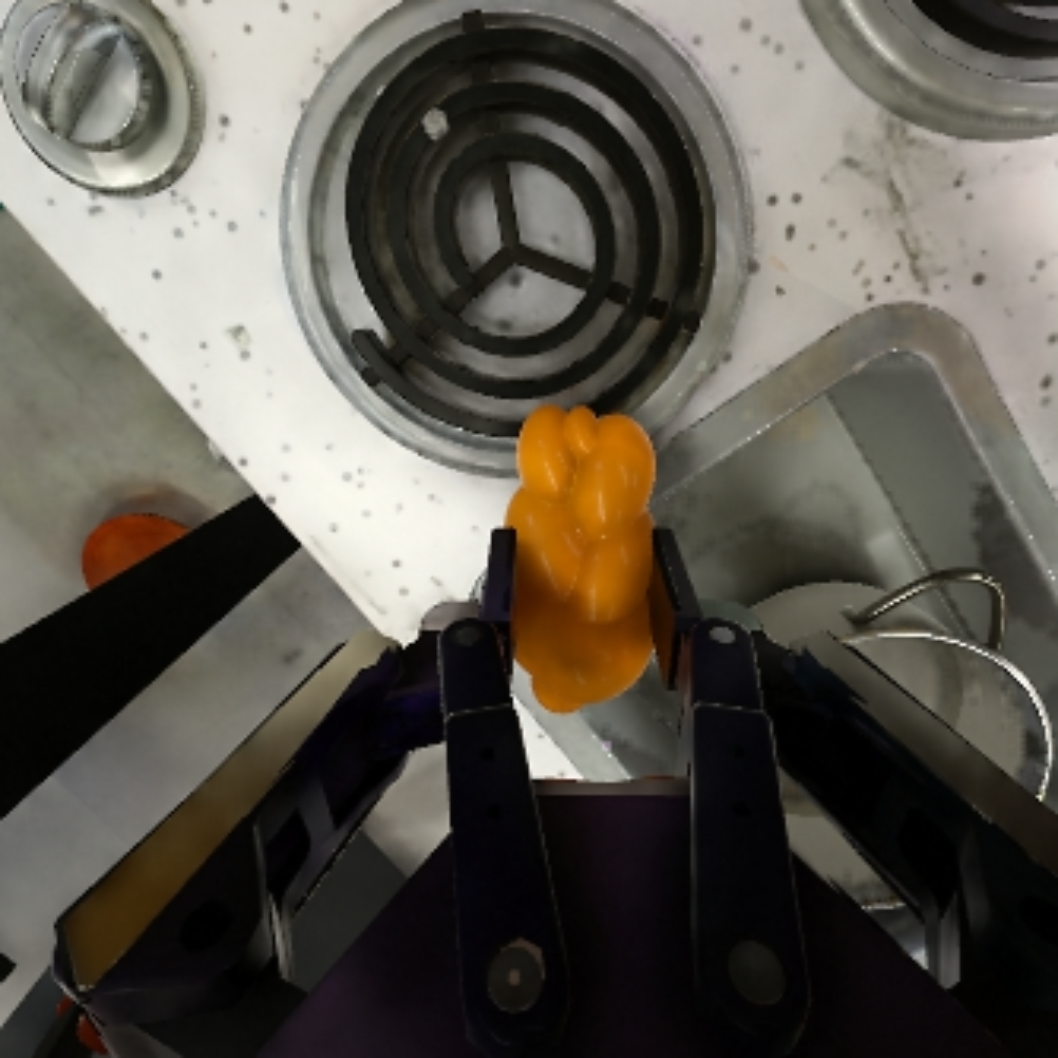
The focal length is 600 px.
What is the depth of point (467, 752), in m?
0.088
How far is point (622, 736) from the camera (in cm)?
24.1
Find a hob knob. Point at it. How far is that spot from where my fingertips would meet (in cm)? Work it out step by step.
Where the fingertips would meet: pixel (581, 561), depth ≈ 16.3 cm
Hob knob: pixel (80, 52), depth ≈ 15.1 cm
Ahead = object depth - fingertip depth = 15.1 - 16.3 = -1.2 cm
Right of the fingertips ≈ -12.5 cm
Down from the fingertips ≈ -12.8 cm
Total distance = √(ahead² + right² + down²) = √((-1.2)² + (-12.5)² + (-12.8)²) = 17.9 cm
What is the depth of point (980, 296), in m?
0.181
